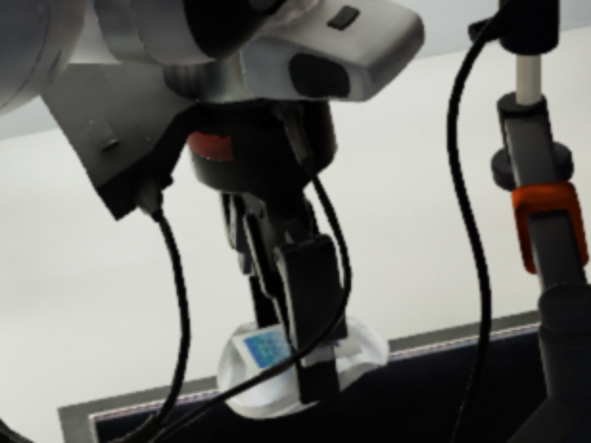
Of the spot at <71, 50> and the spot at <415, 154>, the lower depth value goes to the spot at <71, 50>.
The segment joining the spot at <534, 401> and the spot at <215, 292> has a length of 0.20m.
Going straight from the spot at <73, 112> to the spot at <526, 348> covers 0.34m.
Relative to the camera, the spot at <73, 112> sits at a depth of 2.09m.
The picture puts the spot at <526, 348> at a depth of 2.31m.
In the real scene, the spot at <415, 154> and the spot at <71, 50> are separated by 0.76m, point to point.
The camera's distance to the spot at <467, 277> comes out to 2.36m.
